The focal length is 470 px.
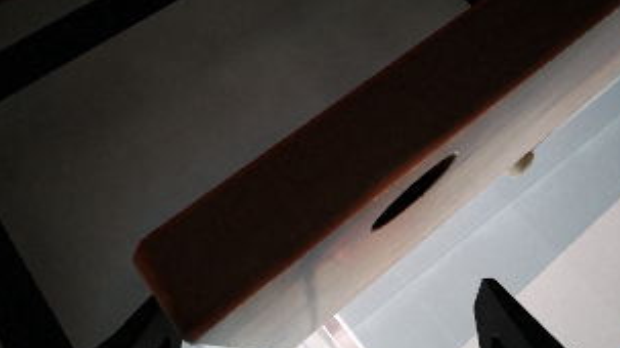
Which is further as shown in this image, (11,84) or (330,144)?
(11,84)

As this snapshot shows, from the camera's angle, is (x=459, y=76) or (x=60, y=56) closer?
(x=459, y=76)

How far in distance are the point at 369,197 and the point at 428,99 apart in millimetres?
26

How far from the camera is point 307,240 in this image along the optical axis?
90 millimetres

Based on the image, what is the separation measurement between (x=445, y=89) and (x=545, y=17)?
3.2 centimetres

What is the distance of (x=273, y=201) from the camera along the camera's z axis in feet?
0.305

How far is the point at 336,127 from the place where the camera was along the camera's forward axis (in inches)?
3.88

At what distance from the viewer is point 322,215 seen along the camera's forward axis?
3.60 inches

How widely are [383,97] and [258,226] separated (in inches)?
1.52

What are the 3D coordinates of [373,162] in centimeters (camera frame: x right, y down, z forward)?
(1.3, -0.2, 9.5)

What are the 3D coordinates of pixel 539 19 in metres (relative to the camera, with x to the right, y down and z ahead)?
(0.054, -0.036, 0.108)

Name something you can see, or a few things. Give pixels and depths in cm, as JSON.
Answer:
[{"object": "wooden cutting board", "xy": [420, 123], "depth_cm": 9.9}]

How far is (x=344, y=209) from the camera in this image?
92 mm

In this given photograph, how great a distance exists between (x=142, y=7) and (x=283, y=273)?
502 millimetres

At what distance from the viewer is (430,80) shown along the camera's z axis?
102 millimetres

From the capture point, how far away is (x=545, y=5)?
0.109 metres

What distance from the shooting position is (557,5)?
10.9 cm
